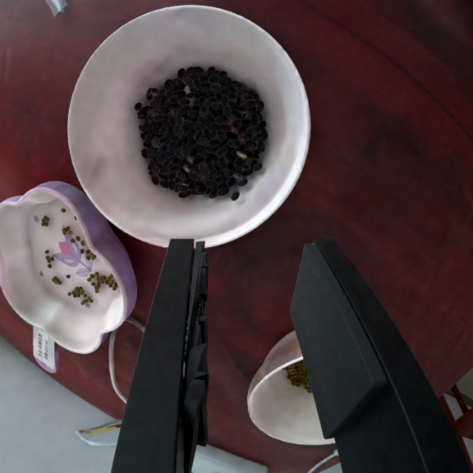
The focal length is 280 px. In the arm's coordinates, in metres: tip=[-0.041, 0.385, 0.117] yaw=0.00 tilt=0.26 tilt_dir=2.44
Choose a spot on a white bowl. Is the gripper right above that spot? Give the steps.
White bowl: pixel (172, 66)
Where the gripper would land: (258, 225)
Offset right in the picture ≈ -0.053 m
Offset up in the picture ≈ 0.087 m
Picture right, in the arm's axes = (cos(yaw), sin(yaw)) = (cos(0.00), sin(0.00)) = (1.000, 0.000)
Picture up, in the arm's axes = (-sin(yaw), cos(yaw)) = (0.000, 1.000)
Move = offset right × picture right + offset up × picture up = -0.053 × (1.000, 0.000) + 0.087 × (0.000, 1.000) = (-0.053, 0.087) m
Target = tip + move = (-0.041, 0.385) + (-0.053, 0.087) = (-0.094, 0.472) m
Distance to move = √((-0.053)² + 0.087²) = 0.102 m
Lined up (within 0.02 m)? 0.102 ≥ 0.02, so no
